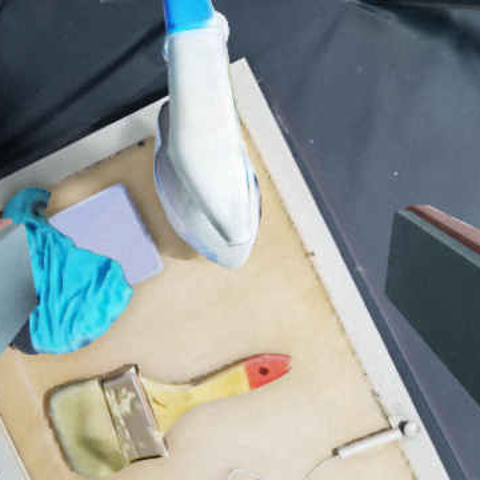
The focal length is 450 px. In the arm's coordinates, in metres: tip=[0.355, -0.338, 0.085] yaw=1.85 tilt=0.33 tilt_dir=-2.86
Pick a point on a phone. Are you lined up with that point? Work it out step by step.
Phone: pixel (94, 220)
Spot straight below the gripper: (206, 236)
Error right in the picture ~ -0.080 m
Error up in the picture ~ 0.014 m
Picture right, in the arm's axes = (cos(yaw), sin(yaw)) = (cos(1.85), sin(1.85)) = (-0.276, 0.961)
Picture up, in the arm's axes = (-sin(yaw), cos(yaw)) = (-0.961, -0.276)
Move = error right * picture right + error up * picture up = -0.080 * (-0.276, 0.961) + 0.014 * (-0.961, -0.276) = (0.009, -0.081) m
New position = tip + move = (0.355, -0.338) + (0.009, -0.081) = (0.364, -0.419) m
Distance to move = sqrt(0.009**2 + (-0.081)**2) = 0.081 m
Lined up (within 0.02 m)? 0.081 >= 0.02, so no
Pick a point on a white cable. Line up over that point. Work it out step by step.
White cable: pixel (395, 434)
Spot straight below the gripper: (206, 236)
Error right in the picture ~ 0.130 m
Error up in the picture ~ -0.144 m
Picture right, in the arm's axes = (cos(yaw), sin(yaw)) = (cos(1.85), sin(1.85)) = (-0.276, 0.961)
Picture up, in the arm's axes = (-sin(yaw), cos(yaw)) = (-0.961, -0.276)
Move = error right * picture right + error up * picture up = 0.130 * (-0.276, 0.961) + (-0.144) * (-0.961, -0.276) = (0.103, 0.165) m
New position = tip + move = (0.355, -0.338) + (0.103, 0.165) = (0.458, -0.173) m
Distance to move = sqrt(0.103**2 + 0.165**2) = 0.195 m
Lined up before the move (within 0.02 m)? 0.195 >= 0.02, so no
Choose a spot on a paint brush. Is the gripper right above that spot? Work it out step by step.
Paint brush: pixel (128, 431)
Spot straight below the gripper: (206, 236)
Error right in the picture ~ -0.058 m
Error up in the picture ~ -0.136 m
Picture right, in the arm's axes = (cos(yaw), sin(yaw)) = (cos(1.85), sin(1.85)) = (-0.276, 0.961)
Picture up, in the arm's axes = (-sin(yaw), cos(yaw)) = (-0.961, -0.276)
Move = error right * picture right + error up * picture up = -0.058 * (-0.276, 0.961) + (-0.136) * (-0.961, -0.276) = (0.147, -0.018) m
New position = tip + move = (0.355, -0.338) + (0.147, -0.018) = (0.502, -0.356) m
Distance to move = sqrt(0.147**2 + (-0.018)**2) = 0.148 m
Lined up (within 0.02 m)? 0.148 >= 0.02, so no
